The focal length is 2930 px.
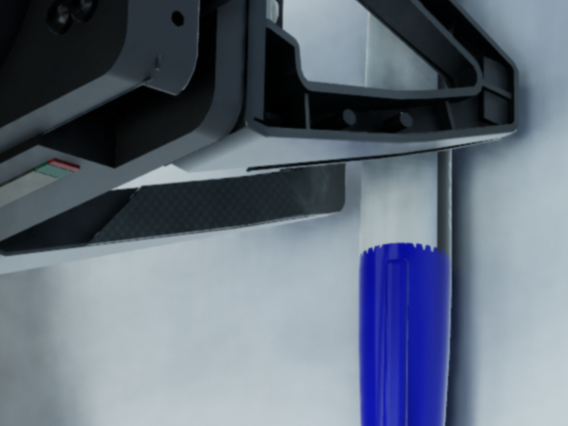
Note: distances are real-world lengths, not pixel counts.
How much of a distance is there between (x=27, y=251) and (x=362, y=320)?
0.060m

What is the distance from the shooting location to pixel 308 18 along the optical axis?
1.897ft

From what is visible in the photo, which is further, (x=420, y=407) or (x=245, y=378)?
(x=245, y=378)

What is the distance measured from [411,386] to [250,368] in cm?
6.9

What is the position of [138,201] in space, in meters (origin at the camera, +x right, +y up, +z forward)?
(-0.025, 0.002, 0.514)

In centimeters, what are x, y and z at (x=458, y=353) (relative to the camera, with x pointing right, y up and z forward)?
(3.1, -2.5, 51.7)

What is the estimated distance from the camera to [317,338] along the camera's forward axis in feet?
1.808

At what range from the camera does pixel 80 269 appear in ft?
2.047

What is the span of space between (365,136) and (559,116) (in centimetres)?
5.0

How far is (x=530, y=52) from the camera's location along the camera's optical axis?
0.521 meters

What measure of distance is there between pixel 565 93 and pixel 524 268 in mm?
31

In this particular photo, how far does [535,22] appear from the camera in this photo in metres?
0.522

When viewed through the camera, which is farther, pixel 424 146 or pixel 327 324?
pixel 327 324

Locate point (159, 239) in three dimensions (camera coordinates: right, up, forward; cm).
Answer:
(-2.2, -0.5, 52.1)

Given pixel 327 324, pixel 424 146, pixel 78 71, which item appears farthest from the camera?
pixel 327 324

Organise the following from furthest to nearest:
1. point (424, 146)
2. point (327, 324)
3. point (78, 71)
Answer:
point (327, 324) → point (424, 146) → point (78, 71)

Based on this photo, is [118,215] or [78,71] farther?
[118,215]

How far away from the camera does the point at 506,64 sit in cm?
51.3

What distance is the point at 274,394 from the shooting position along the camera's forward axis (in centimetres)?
55.8

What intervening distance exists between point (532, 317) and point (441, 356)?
0.69 inches

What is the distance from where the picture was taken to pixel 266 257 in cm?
57.1

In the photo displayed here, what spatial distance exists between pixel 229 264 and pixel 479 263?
0.251 ft

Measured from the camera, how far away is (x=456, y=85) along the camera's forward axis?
1.669ft
